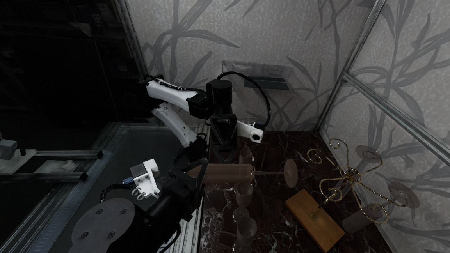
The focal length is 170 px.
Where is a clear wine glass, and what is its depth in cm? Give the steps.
Location: (366, 154)
Edges: (360, 157), (381, 157)
Span in the image = 381 - 360 = 21 px
True span ≈ 6.5 cm
Depth = focal length · true span / span in the image = 170 · 6.5 / 21 = 52.6 cm
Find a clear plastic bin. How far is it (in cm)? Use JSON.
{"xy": [264, 72], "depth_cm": 86.0}
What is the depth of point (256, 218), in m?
0.659
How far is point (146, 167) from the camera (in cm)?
33.5
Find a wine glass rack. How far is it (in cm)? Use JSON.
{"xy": [304, 203], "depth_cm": 70.0}
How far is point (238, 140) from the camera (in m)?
0.978
